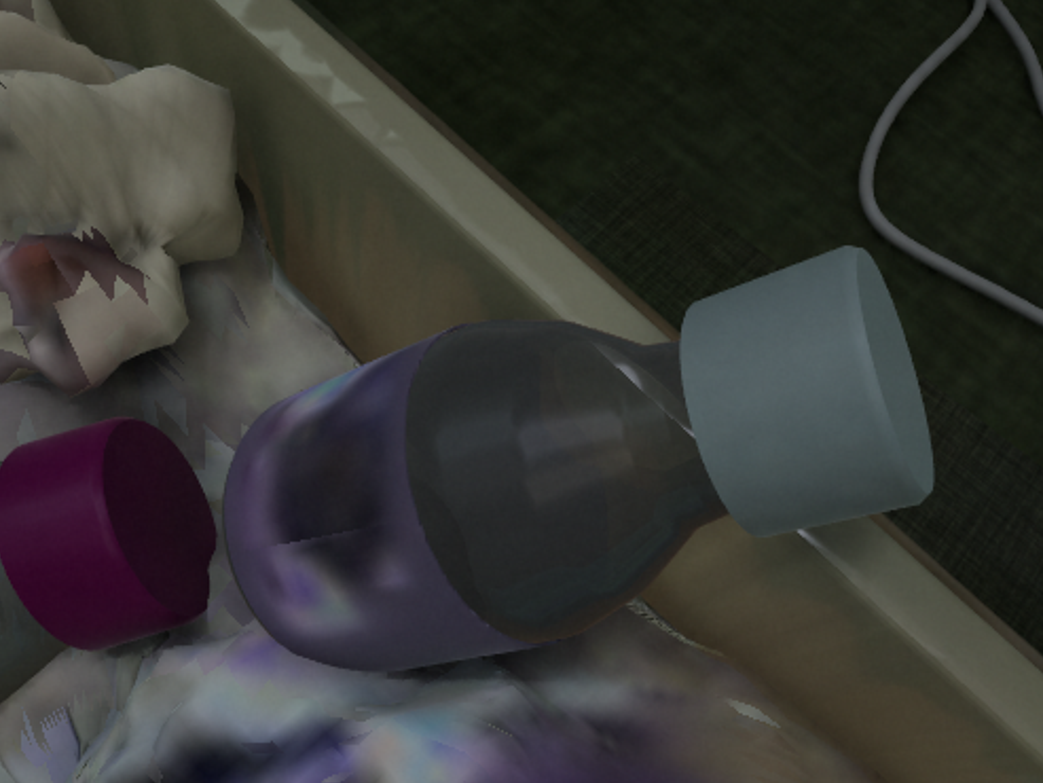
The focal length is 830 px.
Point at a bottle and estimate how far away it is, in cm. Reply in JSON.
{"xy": [468, 532], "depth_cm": 10.7}
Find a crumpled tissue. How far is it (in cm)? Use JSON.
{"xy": [49, 316], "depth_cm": 13.7}
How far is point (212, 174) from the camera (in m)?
0.158
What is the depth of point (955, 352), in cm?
62.0
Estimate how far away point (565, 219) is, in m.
0.602
